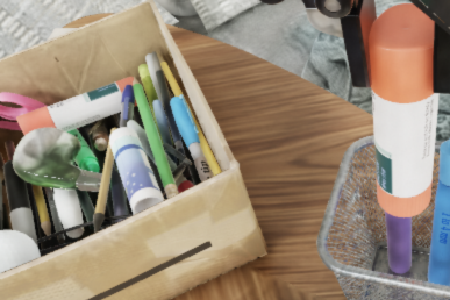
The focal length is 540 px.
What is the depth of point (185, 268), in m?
0.393
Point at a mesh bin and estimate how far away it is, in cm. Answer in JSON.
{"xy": [387, 284], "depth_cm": 27.9}
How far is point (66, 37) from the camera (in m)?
0.474
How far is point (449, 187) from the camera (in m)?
0.322
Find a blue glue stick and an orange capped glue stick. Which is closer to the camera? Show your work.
Blue glue stick: pixel (129, 171), depth ≈ 39.1 cm
Orange capped glue stick: pixel (84, 115), depth ≈ 47.5 cm
Comparison: 39.1 < 47.5
Answer: blue glue stick
